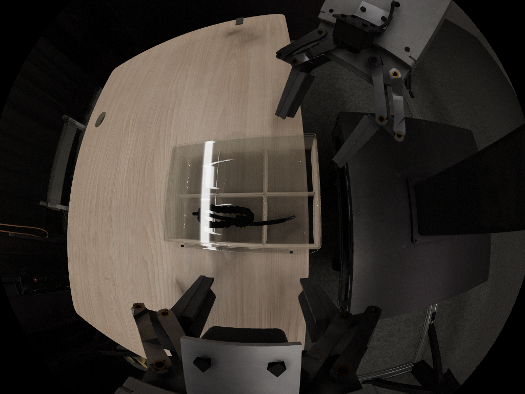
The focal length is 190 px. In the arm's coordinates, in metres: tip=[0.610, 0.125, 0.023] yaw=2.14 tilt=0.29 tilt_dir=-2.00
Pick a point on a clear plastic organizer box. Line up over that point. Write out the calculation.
Clear plastic organizer box: pixel (266, 191)
Where the gripper would land: (267, 269)
Offset right in the picture ≈ 0.006 m
Offset up in the picture ≈ 0.087 m
Picture right, in the arm's axes = (cos(yaw), sin(yaw)) = (cos(2.14), sin(2.14)) = (-0.539, 0.842)
Picture up, in the arm's axes = (-sin(yaw), cos(yaw)) = (-0.842, -0.539)
Move = offset right × picture right + offset up × picture up = 0.006 × (-0.539, 0.842) + 0.087 × (-0.842, -0.539) = (-0.076, -0.042) m
Target = tip + move = (0.610, 0.125) + (-0.076, -0.042) = (0.534, 0.083) m
Distance to move = √((-0.076)² + (-0.042)²) = 0.087 m
Lined up already (within 0.02 m)? 0.087 ≥ 0.02, so no
